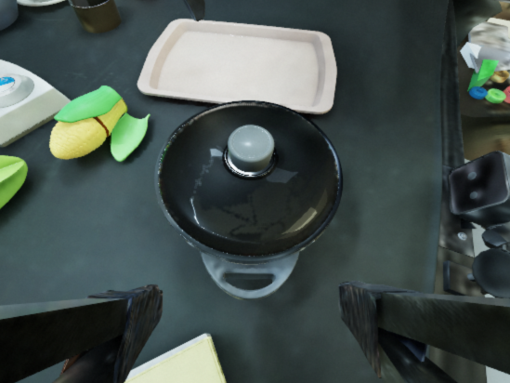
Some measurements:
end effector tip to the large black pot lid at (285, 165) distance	81mm
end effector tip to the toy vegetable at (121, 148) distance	205mm
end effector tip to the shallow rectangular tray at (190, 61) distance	300mm
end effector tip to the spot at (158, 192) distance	85mm
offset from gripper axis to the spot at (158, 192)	54mm to the left, 37mm up
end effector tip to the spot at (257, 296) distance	45mm
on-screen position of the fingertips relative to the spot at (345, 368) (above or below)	above
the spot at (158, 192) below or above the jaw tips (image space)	above
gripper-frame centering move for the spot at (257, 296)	6mm to the right, 19mm down
